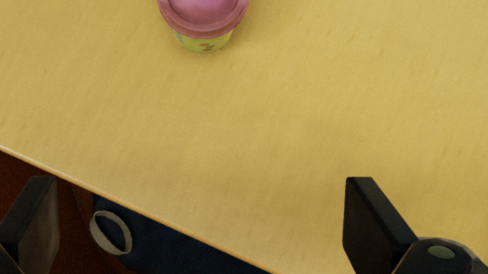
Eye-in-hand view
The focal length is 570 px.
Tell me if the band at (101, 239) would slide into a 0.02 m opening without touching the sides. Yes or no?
no
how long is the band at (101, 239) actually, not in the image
I'd say 4.9 cm.
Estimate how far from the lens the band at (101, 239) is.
56.6 cm.
